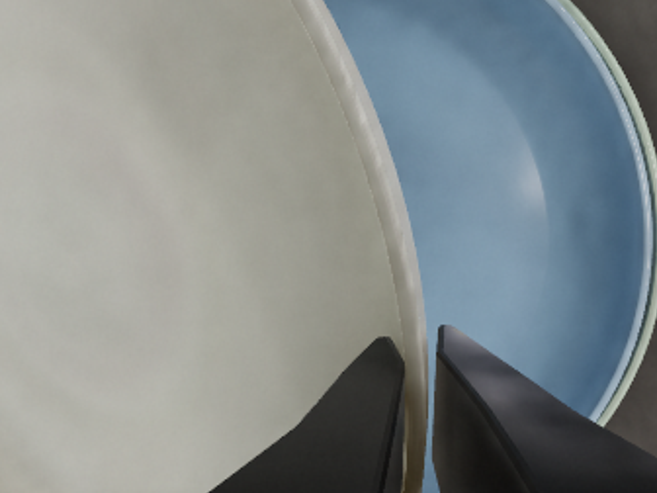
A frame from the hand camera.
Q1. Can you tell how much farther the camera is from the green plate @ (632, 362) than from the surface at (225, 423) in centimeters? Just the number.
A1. 4.1

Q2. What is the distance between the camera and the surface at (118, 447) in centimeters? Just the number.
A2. 16.7

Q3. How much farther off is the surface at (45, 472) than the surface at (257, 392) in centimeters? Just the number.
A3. 5.6

